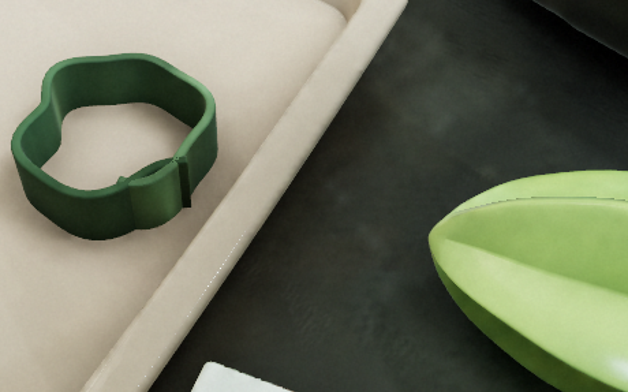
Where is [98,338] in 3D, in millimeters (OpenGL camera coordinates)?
(-43, -29, -193)

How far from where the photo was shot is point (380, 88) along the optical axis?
242mm

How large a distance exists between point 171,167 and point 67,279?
3.2 cm

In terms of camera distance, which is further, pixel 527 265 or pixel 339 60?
pixel 339 60

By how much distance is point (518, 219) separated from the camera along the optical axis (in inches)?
6.89

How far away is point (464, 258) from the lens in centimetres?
18.2

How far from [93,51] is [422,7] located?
0.090 meters

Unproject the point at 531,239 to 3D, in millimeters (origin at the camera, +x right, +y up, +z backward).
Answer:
(40, -8, -174)

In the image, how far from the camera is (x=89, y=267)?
202 millimetres

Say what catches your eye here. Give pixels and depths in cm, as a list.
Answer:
- green band (115, 84): 22.4 cm
- green toy vegetable (522, 273): 17.6 cm

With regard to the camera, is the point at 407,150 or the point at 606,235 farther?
the point at 407,150

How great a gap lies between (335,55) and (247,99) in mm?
24

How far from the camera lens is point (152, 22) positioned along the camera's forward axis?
9.74 inches

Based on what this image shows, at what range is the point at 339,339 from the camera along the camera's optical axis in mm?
198

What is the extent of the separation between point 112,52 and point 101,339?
3.18 inches

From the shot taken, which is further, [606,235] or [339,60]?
[339,60]

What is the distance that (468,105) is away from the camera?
240mm

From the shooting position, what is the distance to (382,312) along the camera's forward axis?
0.664 ft
